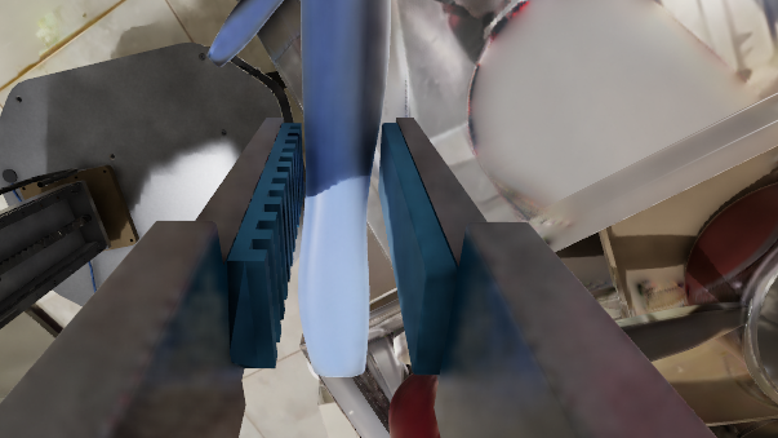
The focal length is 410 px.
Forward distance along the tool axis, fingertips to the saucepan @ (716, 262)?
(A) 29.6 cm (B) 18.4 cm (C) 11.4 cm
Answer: B
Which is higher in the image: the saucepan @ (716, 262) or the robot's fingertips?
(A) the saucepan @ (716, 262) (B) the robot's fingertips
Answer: B
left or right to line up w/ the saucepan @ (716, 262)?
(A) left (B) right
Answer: B
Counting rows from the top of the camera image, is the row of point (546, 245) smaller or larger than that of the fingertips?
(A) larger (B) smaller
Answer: A
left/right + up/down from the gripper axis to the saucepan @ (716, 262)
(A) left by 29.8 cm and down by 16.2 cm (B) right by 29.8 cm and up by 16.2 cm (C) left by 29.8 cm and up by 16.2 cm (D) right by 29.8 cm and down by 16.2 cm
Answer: D
